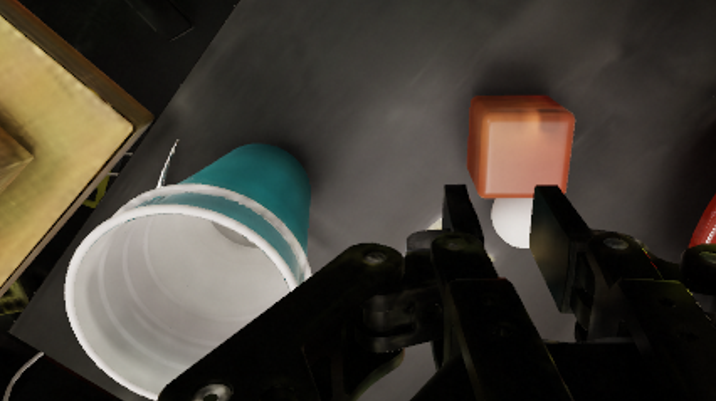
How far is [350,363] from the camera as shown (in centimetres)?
12.2

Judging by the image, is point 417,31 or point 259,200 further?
point 417,31

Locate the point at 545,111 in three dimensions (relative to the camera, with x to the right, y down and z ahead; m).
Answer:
(0.095, -0.045, 0.273)

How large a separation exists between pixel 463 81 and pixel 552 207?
7.27 inches

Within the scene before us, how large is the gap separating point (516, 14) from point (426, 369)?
0.822ft

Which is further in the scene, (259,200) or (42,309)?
(42,309)

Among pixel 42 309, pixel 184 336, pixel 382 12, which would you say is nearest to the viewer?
pixel 184 336

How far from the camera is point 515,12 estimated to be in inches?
11.76

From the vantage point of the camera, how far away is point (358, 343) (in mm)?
123

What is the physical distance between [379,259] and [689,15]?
27.5 cm

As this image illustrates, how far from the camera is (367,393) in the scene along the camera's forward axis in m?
0.41

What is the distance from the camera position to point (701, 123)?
1.034ft

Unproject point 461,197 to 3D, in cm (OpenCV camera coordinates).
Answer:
(2.9, -0.1, 15.4)

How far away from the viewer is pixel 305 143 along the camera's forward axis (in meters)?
0.34

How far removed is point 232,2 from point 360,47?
78.4 centimetres

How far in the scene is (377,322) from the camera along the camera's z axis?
120mm

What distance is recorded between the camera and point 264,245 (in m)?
0.21
